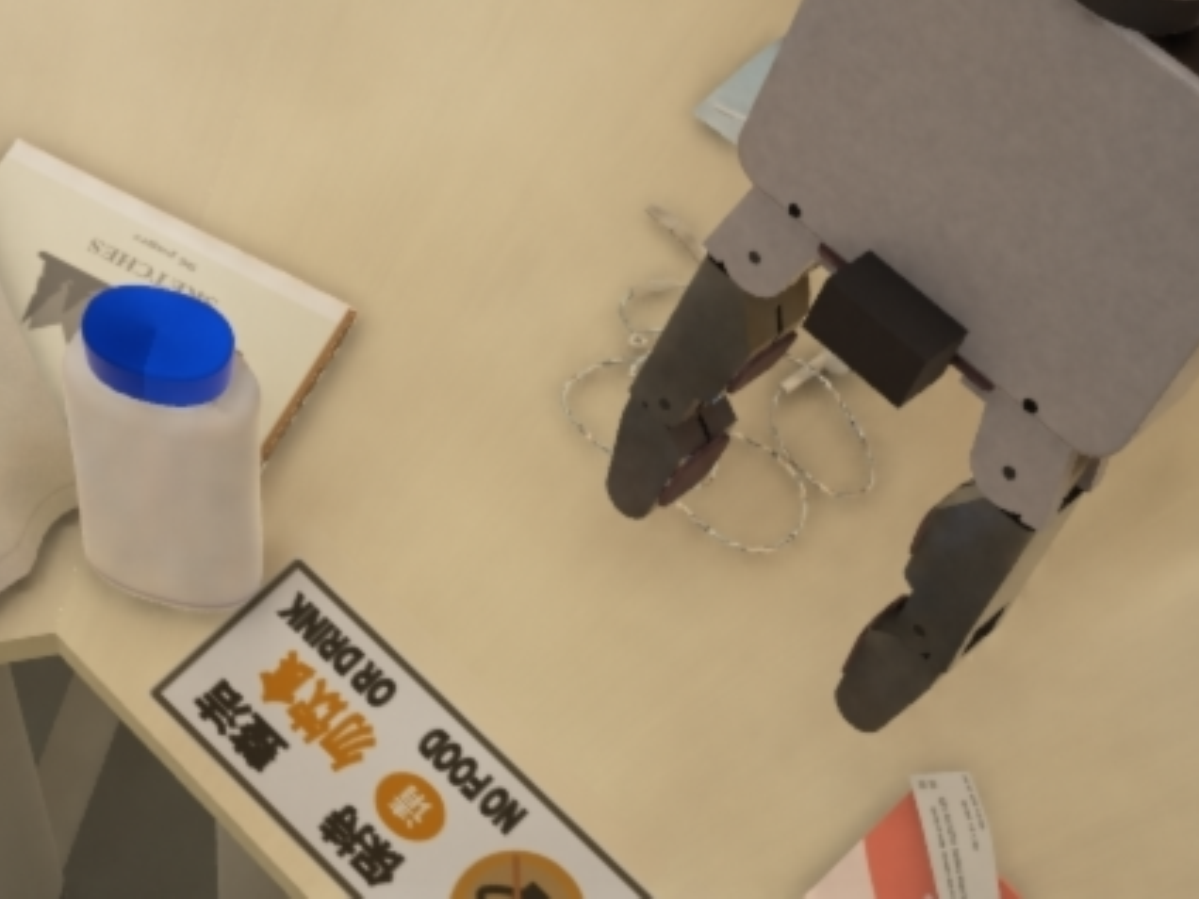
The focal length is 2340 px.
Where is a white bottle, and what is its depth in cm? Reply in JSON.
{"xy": [205, 538], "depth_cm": 86.5}
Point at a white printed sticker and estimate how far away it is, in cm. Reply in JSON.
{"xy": [335, 711], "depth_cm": 92.5}
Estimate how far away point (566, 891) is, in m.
0.90
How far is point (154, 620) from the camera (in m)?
0.94
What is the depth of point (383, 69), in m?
1.06
